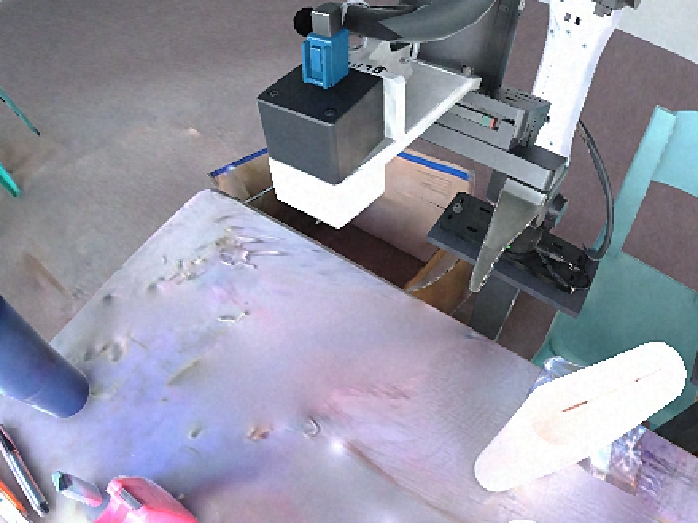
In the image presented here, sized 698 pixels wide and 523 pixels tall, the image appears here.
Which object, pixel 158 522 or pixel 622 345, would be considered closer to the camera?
pixel 158 522

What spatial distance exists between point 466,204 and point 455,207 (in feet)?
0.073

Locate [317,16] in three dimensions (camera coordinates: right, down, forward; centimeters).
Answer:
(-0.8, -6.9, 12.6)

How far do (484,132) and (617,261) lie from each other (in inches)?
39.14

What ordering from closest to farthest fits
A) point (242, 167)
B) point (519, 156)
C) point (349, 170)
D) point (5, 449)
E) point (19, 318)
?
point (349, 170)
point (519, 156)
point (19, 318)
point (5, 449)
point (242, 167)

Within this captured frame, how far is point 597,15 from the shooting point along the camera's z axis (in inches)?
13.71

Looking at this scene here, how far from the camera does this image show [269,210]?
107.4 centimetres

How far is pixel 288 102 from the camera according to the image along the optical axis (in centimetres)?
13.8

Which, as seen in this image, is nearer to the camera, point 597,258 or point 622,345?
point 597,258

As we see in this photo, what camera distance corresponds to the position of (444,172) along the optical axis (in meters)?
0.930

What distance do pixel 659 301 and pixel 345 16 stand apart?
108.0 centimetres

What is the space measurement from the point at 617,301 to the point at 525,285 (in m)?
0.524

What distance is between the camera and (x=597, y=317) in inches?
36.87

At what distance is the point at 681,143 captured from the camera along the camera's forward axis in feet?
2.637

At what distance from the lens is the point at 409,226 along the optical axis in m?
1.095

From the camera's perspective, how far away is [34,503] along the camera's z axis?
435 millimetres

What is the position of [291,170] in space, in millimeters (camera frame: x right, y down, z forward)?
(-18, -29, 156)
